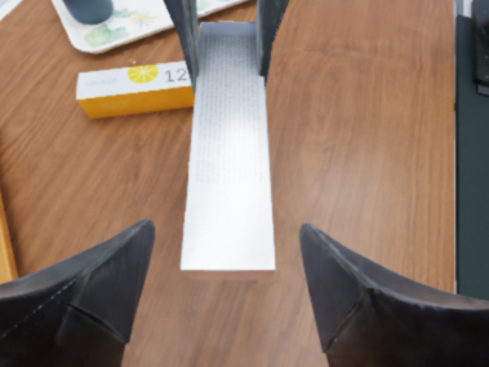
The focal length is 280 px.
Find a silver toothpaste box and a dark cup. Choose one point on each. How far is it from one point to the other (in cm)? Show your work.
Silver toothpaste box: at (239, 115), depth ~ 16.2 cm
Dark cup: at (90, 4), depth ~ 41.5 cm
Difference in the image plane ~ 30.6 cm
Depth difference = 41.5 - 16.2 = 25.3 cm
Total distance = sqrt(difference in the image plane**2 + depth difference**2) = sqrt(30.6**2 + 25.3**2) = 39.7 cm
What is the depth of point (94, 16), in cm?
43.0
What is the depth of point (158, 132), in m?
0.36
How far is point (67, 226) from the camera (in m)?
0.31
